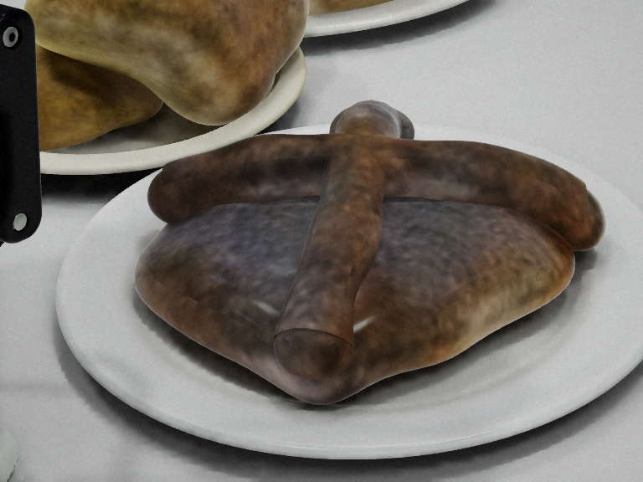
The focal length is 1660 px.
What is the real-world size of the dark brown bread near (267,289) at its longest?
A) 13.6 centimeters
B) 24.2 centimeters
C) 43.4 centimeters
D) 7.6 centimeters
A) 13.6 centimeters
